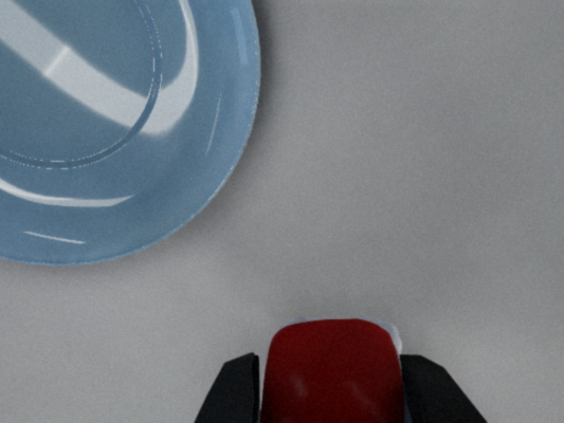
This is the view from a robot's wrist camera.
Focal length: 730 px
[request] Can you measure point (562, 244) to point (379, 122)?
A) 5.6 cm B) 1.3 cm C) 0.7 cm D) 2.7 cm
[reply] A
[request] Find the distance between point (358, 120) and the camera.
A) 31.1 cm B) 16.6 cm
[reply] B
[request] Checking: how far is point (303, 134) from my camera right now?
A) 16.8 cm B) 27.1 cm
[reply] A
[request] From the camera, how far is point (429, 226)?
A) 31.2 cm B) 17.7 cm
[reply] B
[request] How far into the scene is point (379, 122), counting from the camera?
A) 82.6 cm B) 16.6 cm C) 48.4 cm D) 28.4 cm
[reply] B
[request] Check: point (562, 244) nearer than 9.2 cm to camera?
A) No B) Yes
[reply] A
